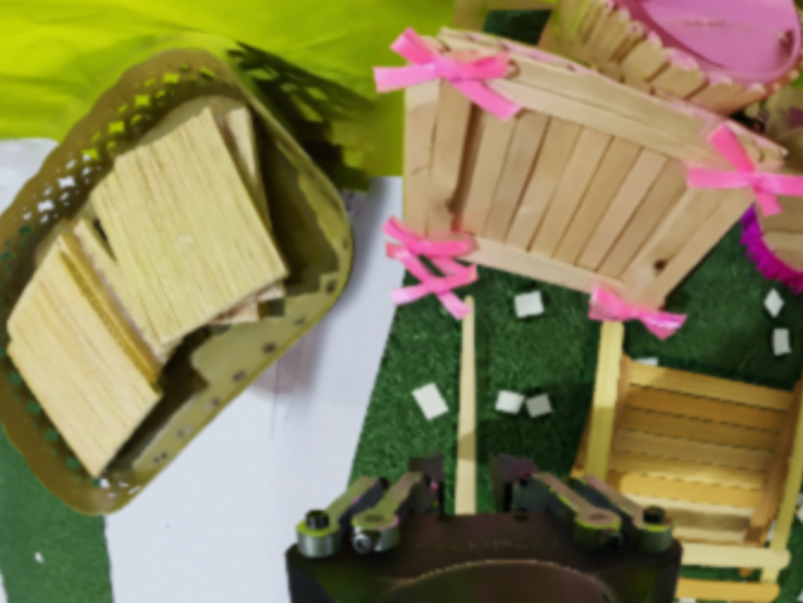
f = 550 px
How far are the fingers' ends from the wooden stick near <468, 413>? 19 mm
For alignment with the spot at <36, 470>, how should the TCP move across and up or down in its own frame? 267 mm to the left, then 37 mm down
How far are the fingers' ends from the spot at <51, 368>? 274 mm
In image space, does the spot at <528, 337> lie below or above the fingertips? above
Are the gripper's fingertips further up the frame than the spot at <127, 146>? no
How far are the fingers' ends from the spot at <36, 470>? 273 mm
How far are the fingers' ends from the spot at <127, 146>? 293 mm
